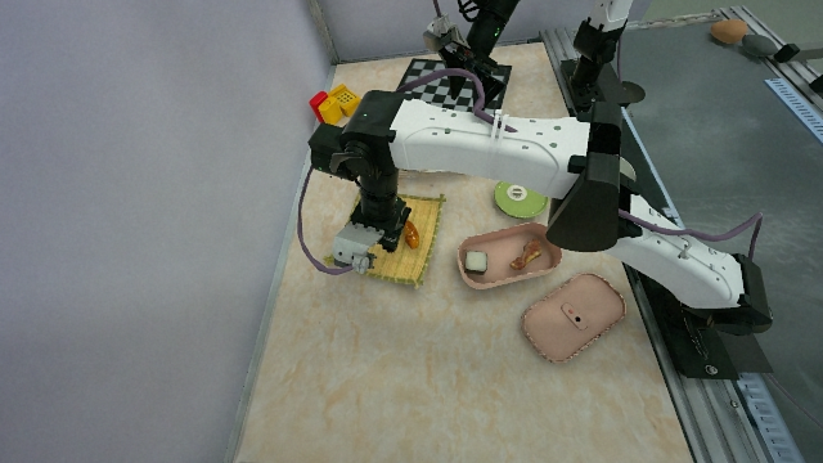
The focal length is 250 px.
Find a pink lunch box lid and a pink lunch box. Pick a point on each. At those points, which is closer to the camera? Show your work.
Pink lunch box lid: pixel (587, 310), depth ≈ 46.2 cm
Pink lunch box: pixel (507, 242), depth ≈ 54.1 cm
Compare the depths: 46.2 < 54.1
Answer: pink lunch box lid
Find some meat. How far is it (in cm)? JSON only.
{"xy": [522, 261], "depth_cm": 49.9}
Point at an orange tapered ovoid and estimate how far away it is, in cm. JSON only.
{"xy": [733, 27], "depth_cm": 70.1}
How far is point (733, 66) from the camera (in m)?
0.692
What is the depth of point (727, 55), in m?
0.712
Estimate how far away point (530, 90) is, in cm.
74.0
